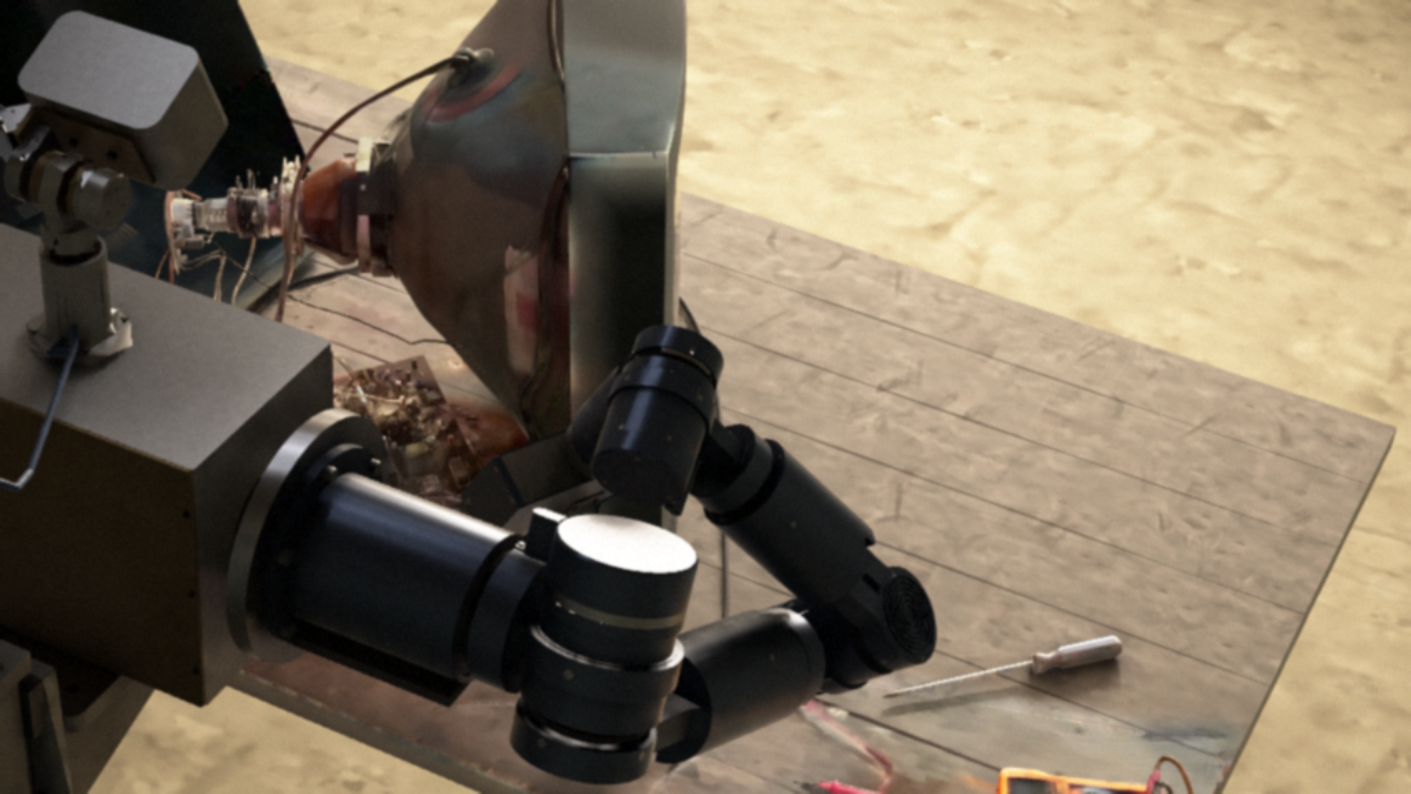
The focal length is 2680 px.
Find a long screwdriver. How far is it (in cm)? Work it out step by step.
Pixel: (1076, 656)
Endpoints: (883, 697), (1121, 644)
Size in the image = sqrt((1121 - 883)^2 + (697 - 644)^2) = 244 px
Real size ≈ 21.8 cm
Depth = focal length * real size / size in the image = 2680 * 21.8 / 244 = 239.4 cm
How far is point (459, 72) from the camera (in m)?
2.244
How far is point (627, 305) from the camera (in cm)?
208.1
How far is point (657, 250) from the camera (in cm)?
205.2
